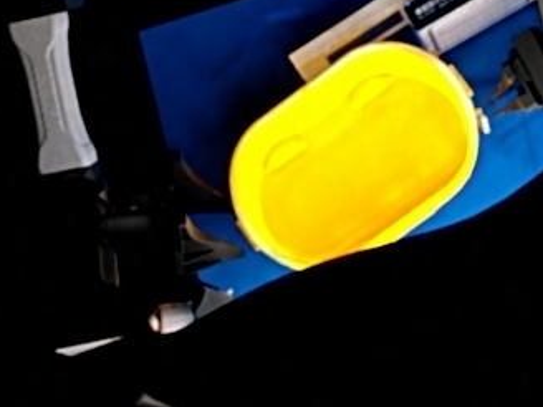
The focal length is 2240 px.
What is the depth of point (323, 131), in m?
2.782
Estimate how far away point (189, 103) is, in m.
2.846
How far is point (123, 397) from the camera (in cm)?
249.2
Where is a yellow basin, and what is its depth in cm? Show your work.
Pixel: (326, 197)
Edge pixels: (248, 238), (461, 79)
Size in pixels = √((461 − 248)² + (238 − 79)²) = 266 px
Physical size ≈ 30.7 cm
Depth = focal length × physical size ÷ size in pixels = 2240 × 30.7 ÷ 266 = 258.5 cm
